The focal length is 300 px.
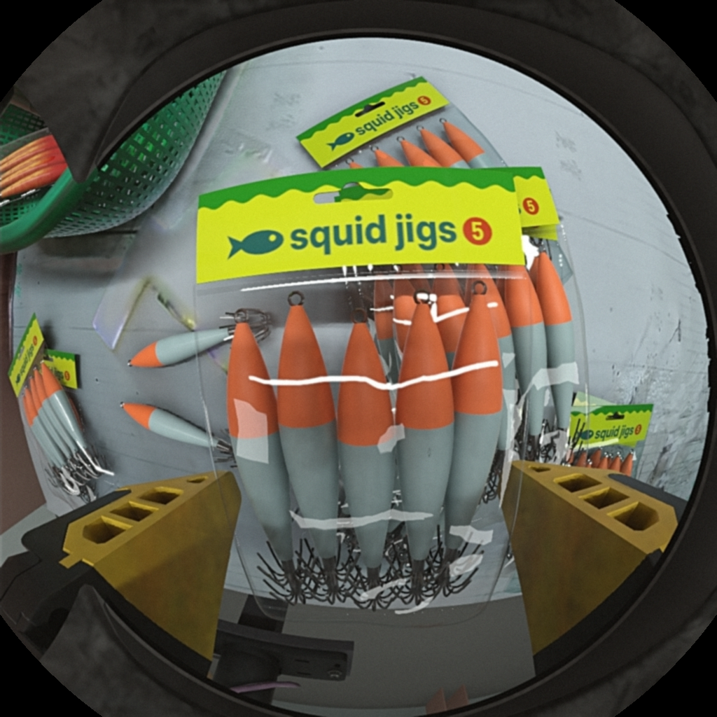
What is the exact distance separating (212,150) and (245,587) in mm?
348

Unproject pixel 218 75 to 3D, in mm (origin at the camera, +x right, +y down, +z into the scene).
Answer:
(-91, -185, 121)

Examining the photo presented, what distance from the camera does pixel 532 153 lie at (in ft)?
0.490

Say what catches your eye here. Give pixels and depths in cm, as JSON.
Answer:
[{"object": "bagged jig pack", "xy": [423, 331], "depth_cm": 7.3}]

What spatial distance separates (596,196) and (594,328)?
0.099m

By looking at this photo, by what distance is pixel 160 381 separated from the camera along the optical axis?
0.176 metres

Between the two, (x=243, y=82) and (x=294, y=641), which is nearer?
(x=243, y=82)

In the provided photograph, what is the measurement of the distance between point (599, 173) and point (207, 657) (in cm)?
33.8

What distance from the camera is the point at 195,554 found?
61 mm

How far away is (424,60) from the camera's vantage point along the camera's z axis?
139mm

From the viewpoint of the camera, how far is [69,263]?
0.163 meters

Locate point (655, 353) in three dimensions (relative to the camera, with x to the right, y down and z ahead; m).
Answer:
(0.250, -0.004, 0.168)

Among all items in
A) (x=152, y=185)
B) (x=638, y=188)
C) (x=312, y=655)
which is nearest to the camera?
(x=152, y=185)

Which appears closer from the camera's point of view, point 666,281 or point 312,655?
point 666,281

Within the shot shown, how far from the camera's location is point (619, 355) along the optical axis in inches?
6.66

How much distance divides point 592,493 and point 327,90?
24.3cm

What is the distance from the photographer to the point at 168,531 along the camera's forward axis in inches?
2.11

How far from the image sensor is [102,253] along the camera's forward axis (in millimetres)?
163
